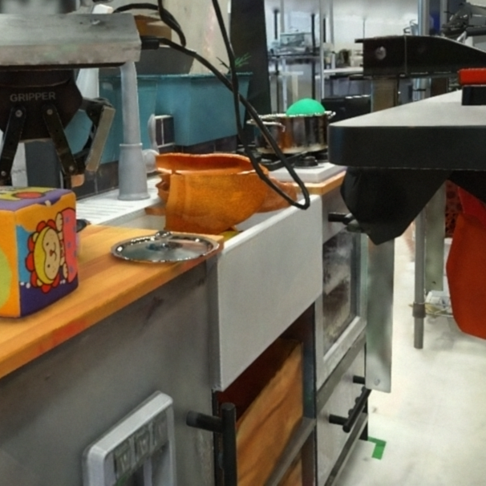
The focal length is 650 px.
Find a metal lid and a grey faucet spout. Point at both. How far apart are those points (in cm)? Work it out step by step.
Metal lid: at (164, 244), depth ~ 60.5 cm
Grey faucet spout: at (131, 127), depth ~ 88.1 cm
Gap across the image ~ 13.5 cm
Depth gap = 88.1 - 60.5 = 27.6 cm
Total distance = sqrt(gap across the image**2 + depth gap**2) = sqrt(13.5**2 + 27.6**2) = 30.7 cm
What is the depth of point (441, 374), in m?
1.58
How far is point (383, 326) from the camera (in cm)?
47.1
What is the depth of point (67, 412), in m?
0.47
